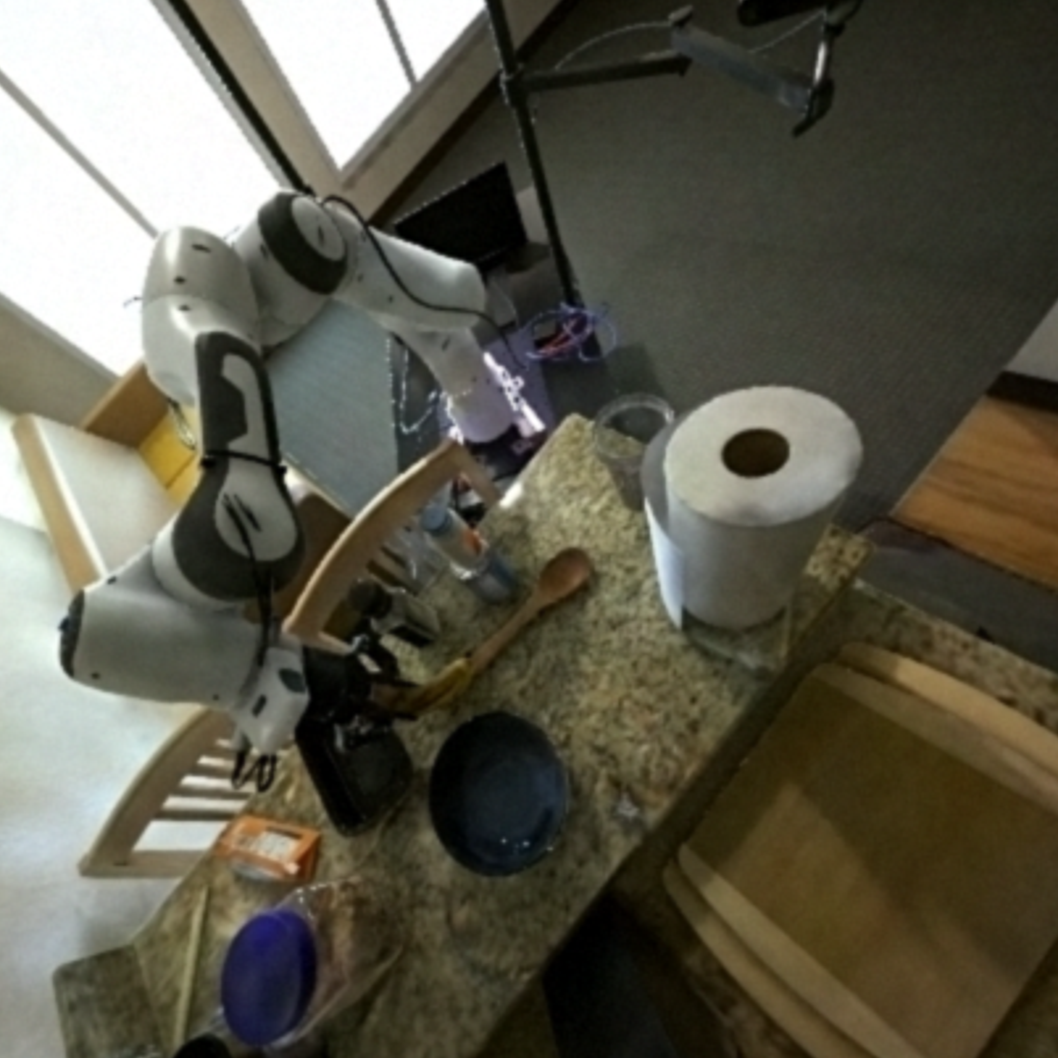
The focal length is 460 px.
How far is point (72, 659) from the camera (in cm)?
35.1
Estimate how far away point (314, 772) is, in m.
0.71
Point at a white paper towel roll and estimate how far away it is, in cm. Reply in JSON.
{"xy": [730, 559], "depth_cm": 41.4}
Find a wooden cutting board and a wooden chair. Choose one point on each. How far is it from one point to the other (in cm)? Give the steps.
Wooden cutting board: pixel (872, 901), depth ≈ 51.1 cm
Wooden chair: pixel (111, 846), depth ≈ 79.3 cm
Gap across the image ≈ 108.8 cm
Depth gap = 79.3 - 51.1 = 28.2 cm
Straight-line distance = √(gap across the image² + depth gap²) = √(108.8² + 28.2²) = 112.4 cm
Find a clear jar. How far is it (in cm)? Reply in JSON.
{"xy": [343, 967], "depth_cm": 50.0}
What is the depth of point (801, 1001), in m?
0.52
